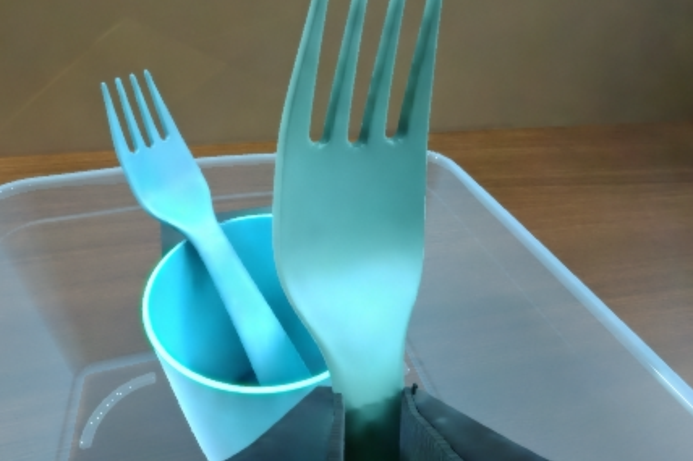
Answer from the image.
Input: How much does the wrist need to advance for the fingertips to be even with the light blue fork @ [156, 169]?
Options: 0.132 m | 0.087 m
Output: 0.087 m
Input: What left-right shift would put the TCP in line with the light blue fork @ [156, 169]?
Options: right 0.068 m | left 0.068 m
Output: left 0.068 m
